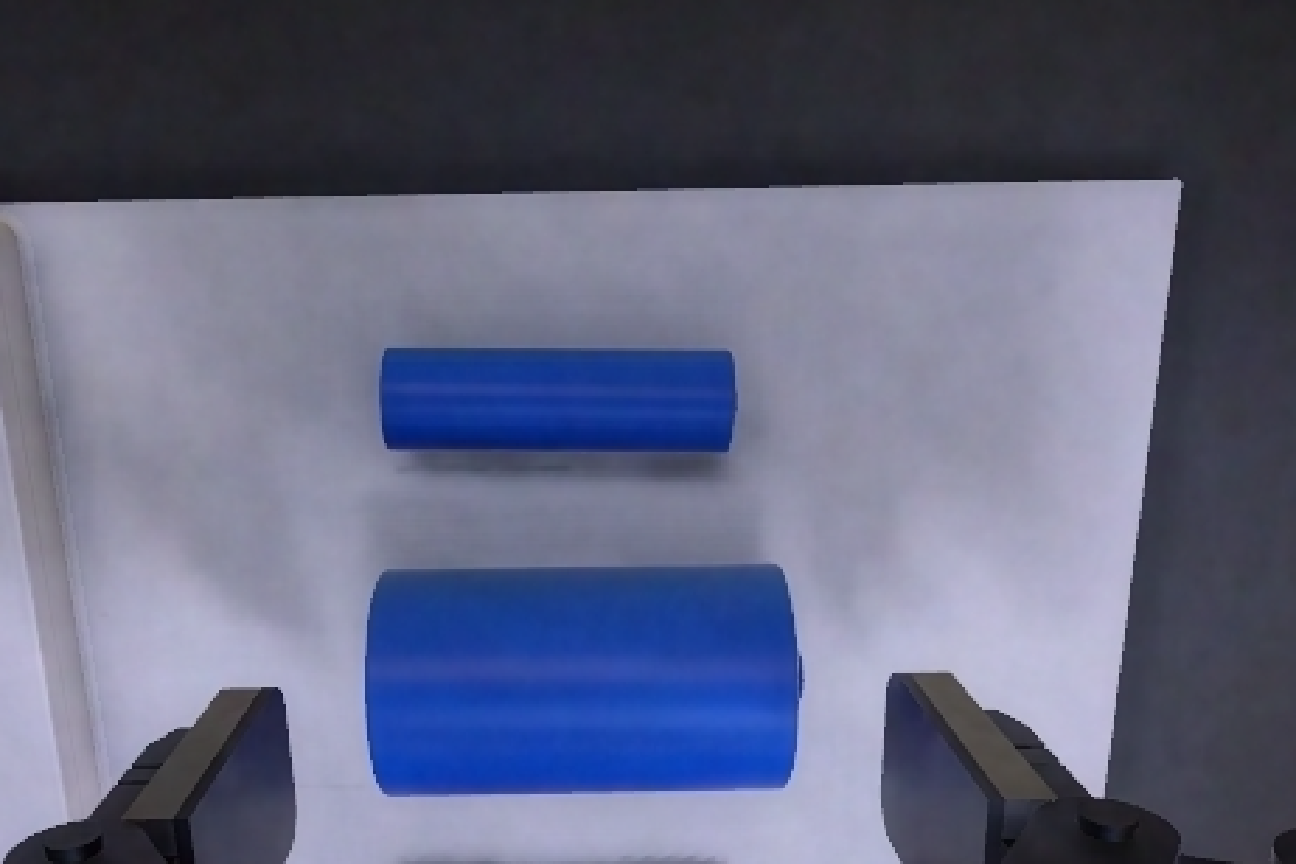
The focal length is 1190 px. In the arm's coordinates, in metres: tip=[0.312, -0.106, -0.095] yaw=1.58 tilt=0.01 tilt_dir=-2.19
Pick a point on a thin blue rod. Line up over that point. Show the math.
Thin blue rod: pixel (699, 391)
Going straight down, the gripper lands at: (586, 729)
Gap right in the picture ≈ 0.017 m
Gap up in the picture ≈ 0.042 m
Picture right, in the arm's axes = (cos(yaw), sin(yaw)) = (cos(1.58), sin(1.58)) = (-0.009, 1.000)
Picture up, in the arm's axes = (-sin(yaw), cos(yaw)) = (-1.000, -0.009)
Move = gap right × picture right + gap up × picture up = 0.017 × (-0.009, 1.000) + 0.042 × (-1.000, -0.009) = (-0.042, 0.017) m
Target = tip + move = (0.312, -0.106) + (-0.042, 0.017) = (0.270, -0.089) m
Length of the move = √((-0.042)² + 0.017²) = 0.045 m
Lined up already (within 0.02 m)? 0.045 ≥ 0.02, so no
